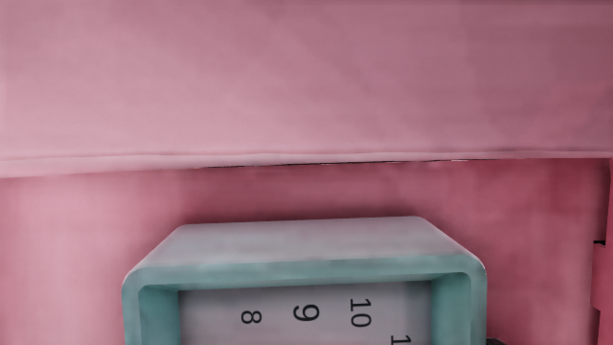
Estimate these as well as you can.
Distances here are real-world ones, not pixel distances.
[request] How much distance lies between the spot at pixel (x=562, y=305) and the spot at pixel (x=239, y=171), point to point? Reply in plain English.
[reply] My estimate is 3.3 inches.
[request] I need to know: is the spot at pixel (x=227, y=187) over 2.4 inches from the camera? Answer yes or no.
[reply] yes
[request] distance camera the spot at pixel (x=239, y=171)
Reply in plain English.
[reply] Its depth is about 3.9 inches.
